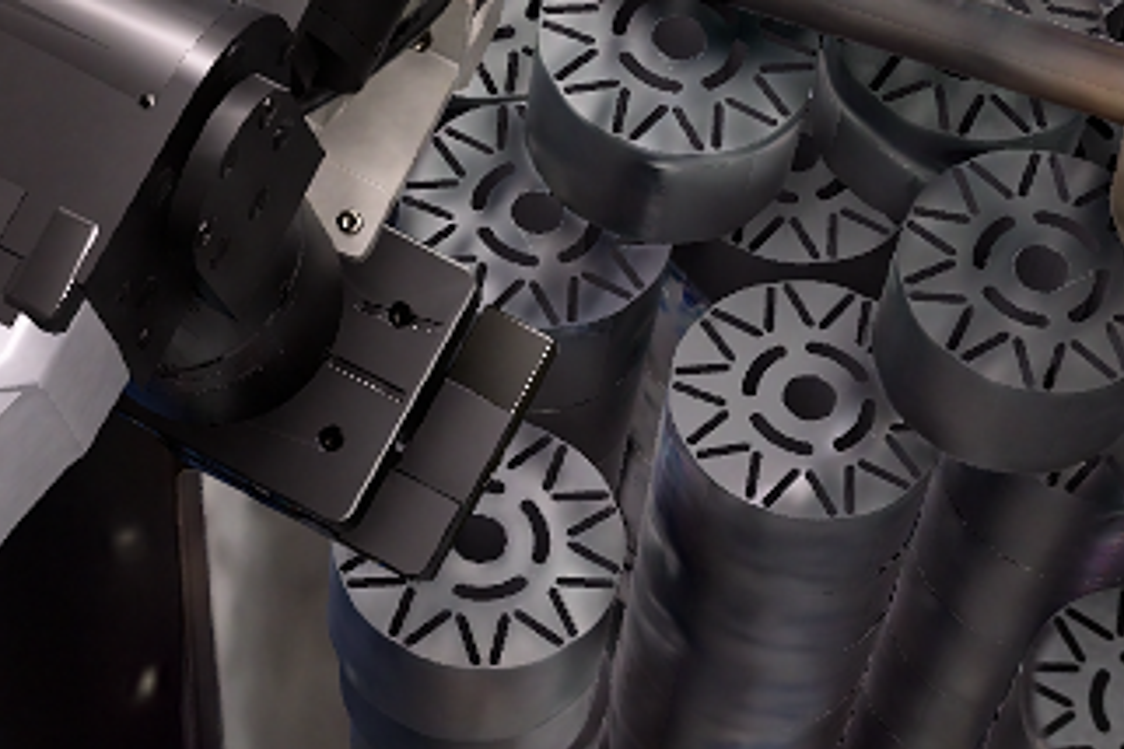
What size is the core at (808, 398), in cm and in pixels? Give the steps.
Actual size ≈ 8.5 cm
Edges: (765, 594), (834, 284)
Apparent size = √((834 - 765)² + (594 - 284)²) = 318 px
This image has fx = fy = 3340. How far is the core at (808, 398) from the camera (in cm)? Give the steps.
Depth = focal length × actual size / apparent size = 3340 × 8.5 / 318 = 89.3 cm
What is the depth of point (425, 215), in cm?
89.2
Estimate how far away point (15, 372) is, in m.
0.541
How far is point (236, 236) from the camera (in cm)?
58.4
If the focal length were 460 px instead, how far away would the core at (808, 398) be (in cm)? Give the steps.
Depth = focal length × actual size / apparent size = 460 × 8.5 / 318 = 12.3 cm
